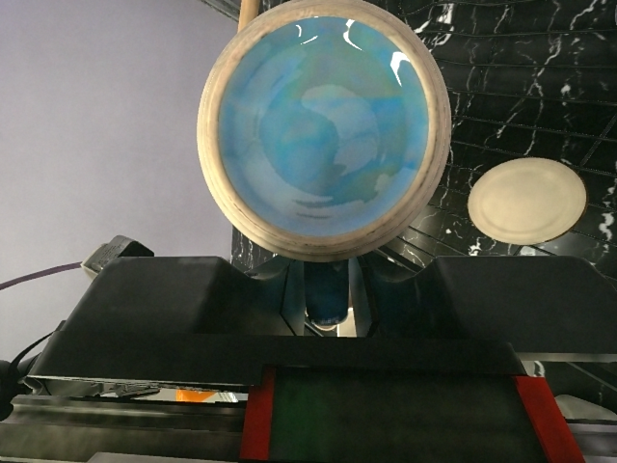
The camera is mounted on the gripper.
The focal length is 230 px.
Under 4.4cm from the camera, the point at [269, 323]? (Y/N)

N

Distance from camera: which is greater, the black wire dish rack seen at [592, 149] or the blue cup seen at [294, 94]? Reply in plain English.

Depth comparison of the black wire dish rack seen at [592, 149] and the blue cup seen at [294, 94]: the farther is the black wire dish rack.

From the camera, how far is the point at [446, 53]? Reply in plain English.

The point at [446, 53] appears at a camera distance of 28.9cm.

